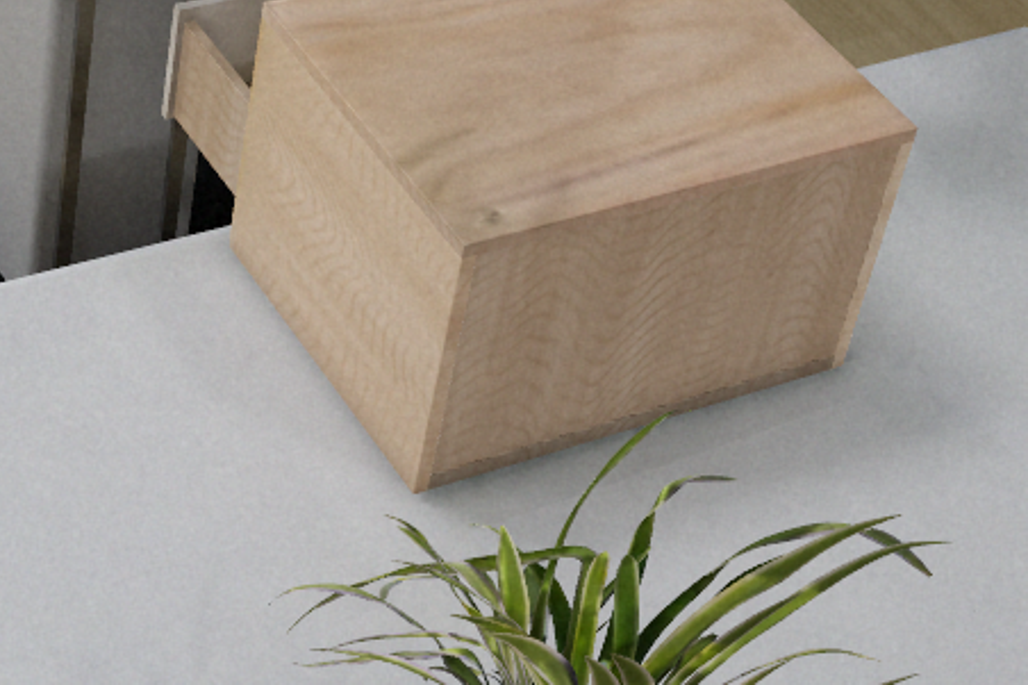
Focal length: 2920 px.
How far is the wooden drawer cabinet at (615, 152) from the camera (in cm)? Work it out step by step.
Actual span ≈ 43.5 cm
Edges: (243, 264), (866, 77)
Span in the image = √((866 − 243)² + (264 − 77)²) = 650 px
Distance = focal length × actual span ÷ span in the image = 2920 × 43.5 ÷ 650 = 195.4 cm
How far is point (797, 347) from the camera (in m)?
1.979
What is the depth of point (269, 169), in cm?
195.6
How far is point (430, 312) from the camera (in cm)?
179.5
